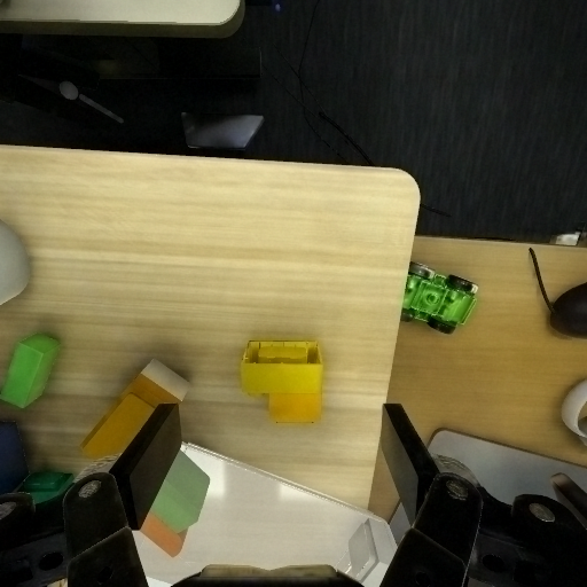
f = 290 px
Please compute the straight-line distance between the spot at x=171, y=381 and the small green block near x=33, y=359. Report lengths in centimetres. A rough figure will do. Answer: 9 cm
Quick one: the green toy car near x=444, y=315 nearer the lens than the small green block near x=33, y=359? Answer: Nope
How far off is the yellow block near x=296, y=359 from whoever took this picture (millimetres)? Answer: 178 mm
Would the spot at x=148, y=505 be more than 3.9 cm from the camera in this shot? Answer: Yep
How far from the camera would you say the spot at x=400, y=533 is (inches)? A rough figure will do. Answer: 17 in
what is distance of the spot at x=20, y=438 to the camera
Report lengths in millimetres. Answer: 223 mm
